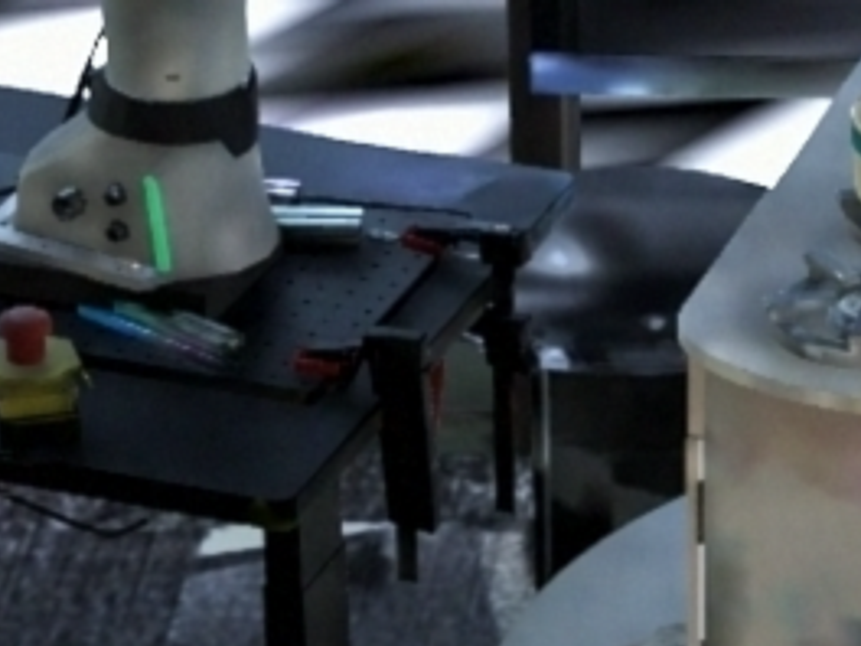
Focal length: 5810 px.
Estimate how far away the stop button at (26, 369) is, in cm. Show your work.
Actual size ≈ 10.5 cm
Opposite edges: (8, 310), (51, 446)
Size in pixels = √((51 - 8)² + (446 - 310)²) = 143 px
Distance = focal length · actual size / size in pixels = 5810 · 10.5 / 143 = 426.6 cm
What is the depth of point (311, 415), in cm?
433.4
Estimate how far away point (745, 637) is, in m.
3.871
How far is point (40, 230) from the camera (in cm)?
445.0
